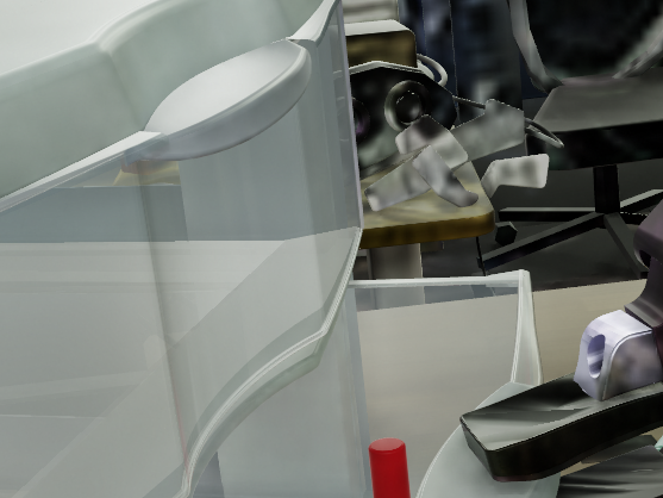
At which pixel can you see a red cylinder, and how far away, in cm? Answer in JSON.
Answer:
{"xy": [389, 471], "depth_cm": 44.6}

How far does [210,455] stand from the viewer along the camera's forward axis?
0.333 m

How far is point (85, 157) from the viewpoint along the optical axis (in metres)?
0.266

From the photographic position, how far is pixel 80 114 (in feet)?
0.880

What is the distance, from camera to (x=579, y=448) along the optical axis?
312 mm

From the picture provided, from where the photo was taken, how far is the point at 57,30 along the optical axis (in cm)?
29.6

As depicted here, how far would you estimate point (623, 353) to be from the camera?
0.312m
